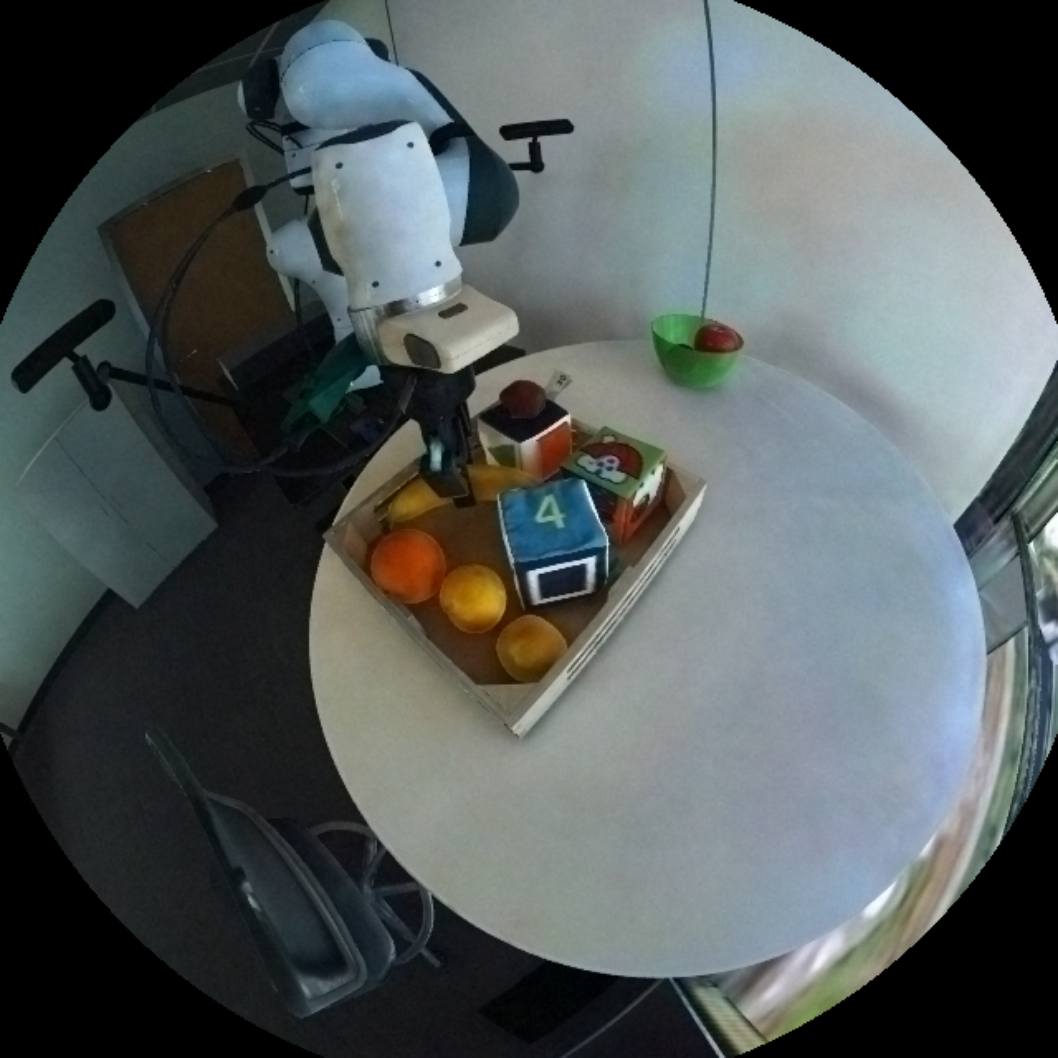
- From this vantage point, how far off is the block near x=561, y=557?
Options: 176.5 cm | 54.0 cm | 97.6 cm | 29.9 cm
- 29.9 cm
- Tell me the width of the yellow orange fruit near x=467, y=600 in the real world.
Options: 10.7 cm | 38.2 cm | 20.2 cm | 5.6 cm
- 5.6 cm
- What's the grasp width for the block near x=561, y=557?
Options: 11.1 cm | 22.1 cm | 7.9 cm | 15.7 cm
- 7.9 cm
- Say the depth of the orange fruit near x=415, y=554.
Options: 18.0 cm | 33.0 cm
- 33.0 cm
